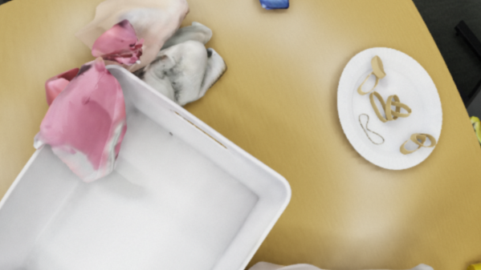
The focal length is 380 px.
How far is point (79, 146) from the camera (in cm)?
45.3
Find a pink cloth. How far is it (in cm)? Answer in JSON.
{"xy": [90, 103], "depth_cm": 44.8}
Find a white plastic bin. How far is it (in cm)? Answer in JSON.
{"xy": [55, 250], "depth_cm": 56.2}
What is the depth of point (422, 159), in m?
0.591
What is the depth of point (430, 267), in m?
0.491
